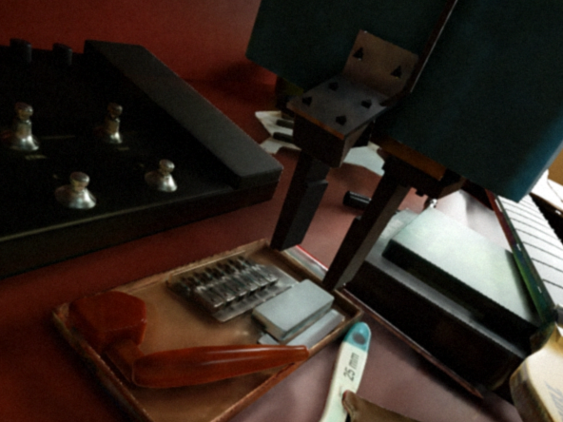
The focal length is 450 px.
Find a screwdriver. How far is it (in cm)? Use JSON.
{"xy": [460, 381], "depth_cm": 28.3}
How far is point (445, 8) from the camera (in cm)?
15.4
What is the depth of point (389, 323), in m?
0.304
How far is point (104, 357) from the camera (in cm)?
20.7
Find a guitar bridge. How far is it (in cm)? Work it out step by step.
Pixel: (234, 289)
Endpoints: (188, 266), (308, 322)
Size in pixels = √((308 − 188)² + (322 − 266)²) = 132 px
Physical size ≈ 8.0 cm
Distance = focal length × physical size ÷ size in pixels = 450 × 8.0 ÷ 132 = 27.3 cm
